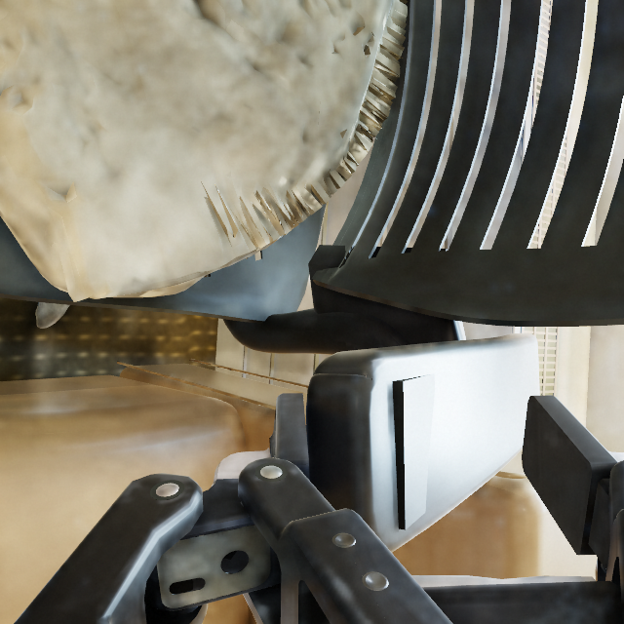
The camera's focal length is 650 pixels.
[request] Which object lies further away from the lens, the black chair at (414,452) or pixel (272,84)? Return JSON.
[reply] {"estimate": "pixel (272,84)"}
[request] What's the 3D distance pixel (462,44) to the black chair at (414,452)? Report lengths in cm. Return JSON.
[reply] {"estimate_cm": 32.8}
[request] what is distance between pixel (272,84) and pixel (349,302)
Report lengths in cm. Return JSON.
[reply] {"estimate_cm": 13.8}
